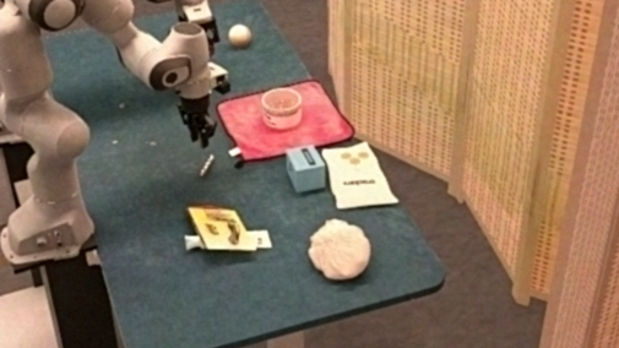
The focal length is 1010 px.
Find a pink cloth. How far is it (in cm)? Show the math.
Pixel: (314, 123)
Opposite edges: (228, 134), (336, 108)
Apparent size = sqrt((336 - 228)^2 + (134 - 108)^2) = 111 px
Actual size: about 31.7 cm
Distance = focal length * actual size / apparent size = 1010 * 31.7 / 111 = 288.4 cm
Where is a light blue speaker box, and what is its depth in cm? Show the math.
Pixel: (310, 164)
Opposite edges: (302, 147), (310, 189)
Apparent size = sqrt((310 - 302)^2 + (189 - 147)^2) = 43 px
Actual size: about 11.1 cm
Distance = focal length * actual size / apparent size = 1010 * 11.1 / 43 = 260.7 cm
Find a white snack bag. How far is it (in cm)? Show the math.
Pixel: (360, 189)
Opposite edges: (330, 183), (381, 170)
Apparent size = sqrt((381 - 330)^2 + (183 - 170)^2) = 53 px
Actual size: about 13.4 cm
Distance = focal length * actual size / apparent size = 1010 * 13.4 / 53 = 255.4 cm
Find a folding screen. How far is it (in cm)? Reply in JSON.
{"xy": [460, 50], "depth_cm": 331.2}
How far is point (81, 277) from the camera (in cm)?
247.6
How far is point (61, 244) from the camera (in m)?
2.391
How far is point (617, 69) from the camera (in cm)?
176.9
